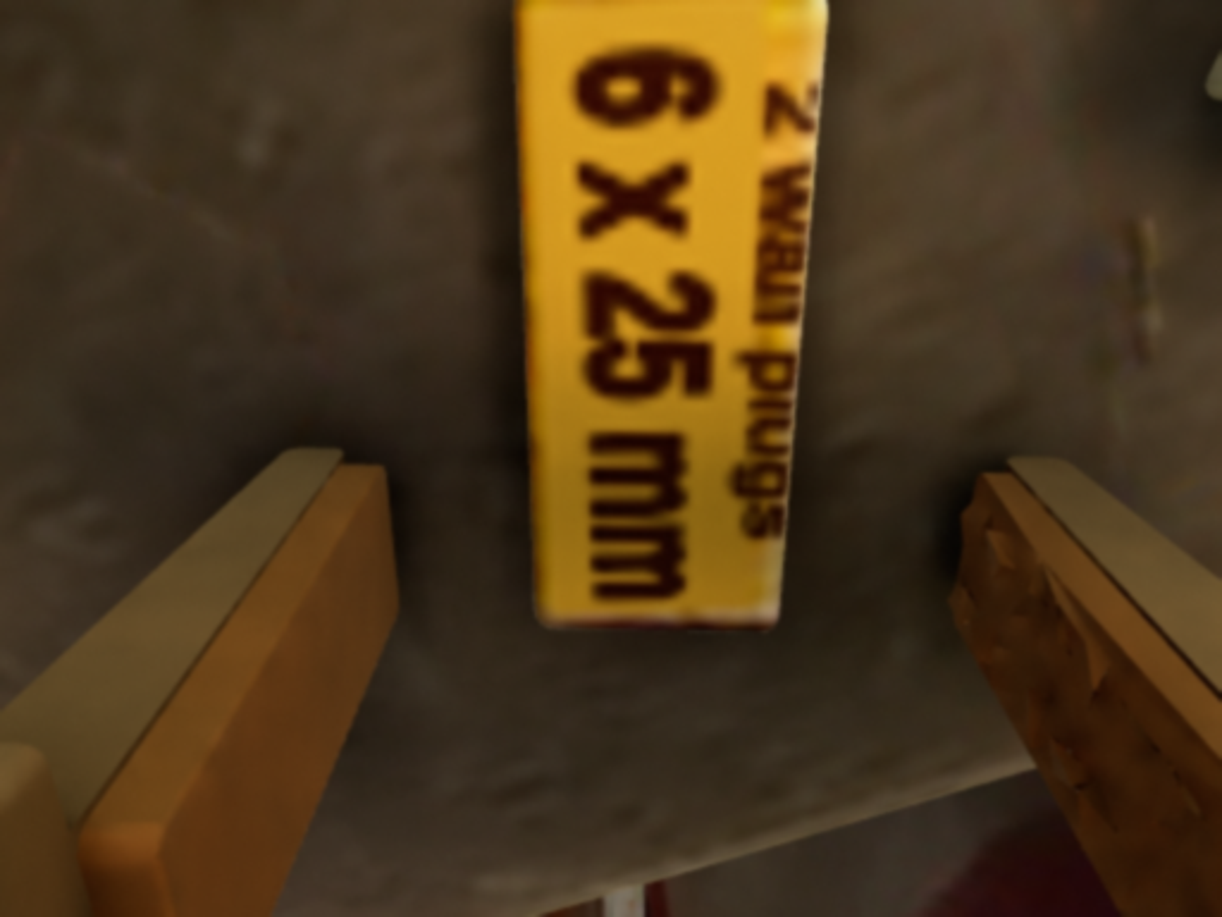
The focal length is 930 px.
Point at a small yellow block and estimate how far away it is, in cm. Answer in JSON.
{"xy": [714, 204], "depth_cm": 5.4}
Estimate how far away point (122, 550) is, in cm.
7.3
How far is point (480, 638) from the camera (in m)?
0.076
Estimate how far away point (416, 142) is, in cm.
6.0
